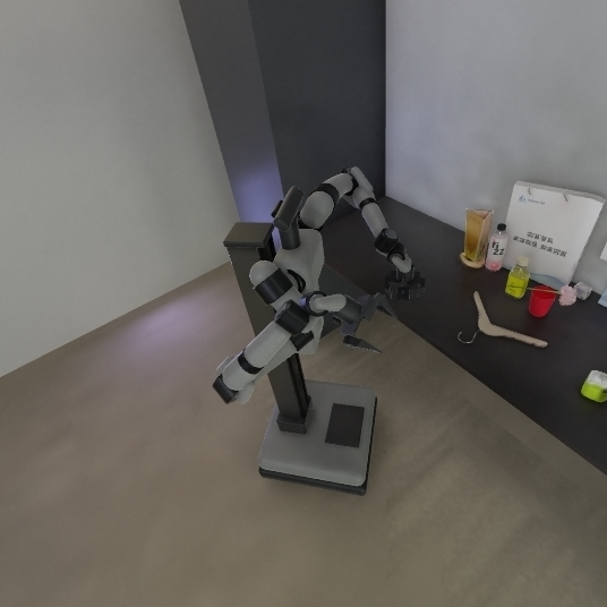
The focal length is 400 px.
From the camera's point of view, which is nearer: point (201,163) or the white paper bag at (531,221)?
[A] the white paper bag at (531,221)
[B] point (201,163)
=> A
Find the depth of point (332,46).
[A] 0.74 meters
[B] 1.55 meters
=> B
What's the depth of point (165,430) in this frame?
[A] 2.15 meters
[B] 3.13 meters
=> A
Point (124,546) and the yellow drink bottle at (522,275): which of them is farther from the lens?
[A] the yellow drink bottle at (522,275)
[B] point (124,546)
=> B
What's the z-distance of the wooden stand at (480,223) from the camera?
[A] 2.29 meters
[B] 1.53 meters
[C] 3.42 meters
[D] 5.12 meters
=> B
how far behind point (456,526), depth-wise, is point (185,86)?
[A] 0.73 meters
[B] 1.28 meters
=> A
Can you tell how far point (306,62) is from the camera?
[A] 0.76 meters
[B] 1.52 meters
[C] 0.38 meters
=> B
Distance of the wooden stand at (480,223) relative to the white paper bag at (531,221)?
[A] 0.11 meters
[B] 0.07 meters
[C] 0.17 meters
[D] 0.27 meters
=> C
